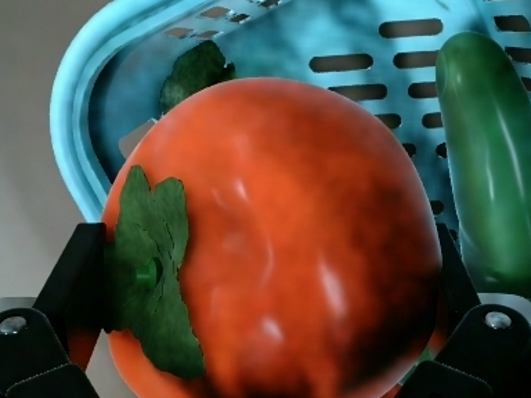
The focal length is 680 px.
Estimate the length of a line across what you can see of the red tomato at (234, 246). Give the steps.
Real span ≈ 7.9 cm
Edges: (103, 245), (440, 248)
Apparent span = √((440 - 103)² + (248 - 245)²) = 337 px
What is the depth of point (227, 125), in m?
0.14
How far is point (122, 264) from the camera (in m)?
0.16
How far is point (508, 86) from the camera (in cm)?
32.4
